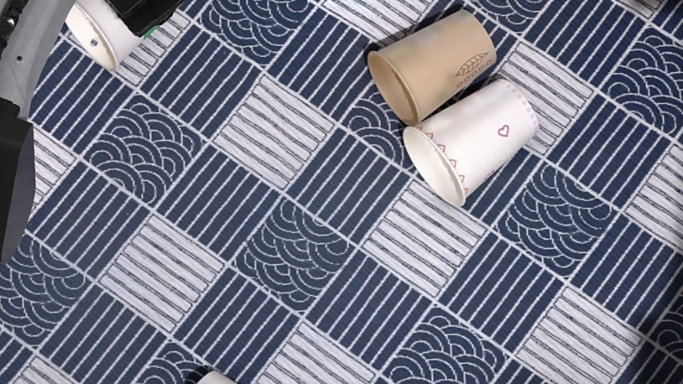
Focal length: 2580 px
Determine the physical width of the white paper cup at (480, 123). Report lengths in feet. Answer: roughly 0.2 feet
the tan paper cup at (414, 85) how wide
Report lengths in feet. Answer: It measures about 0.2 feet.
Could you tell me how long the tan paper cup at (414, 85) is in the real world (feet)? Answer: That's around 0.3 feet.
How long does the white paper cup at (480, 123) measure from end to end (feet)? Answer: Best guess, 0.4 feet.
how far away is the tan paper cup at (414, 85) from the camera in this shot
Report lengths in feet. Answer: 6.8 feet, roughly.
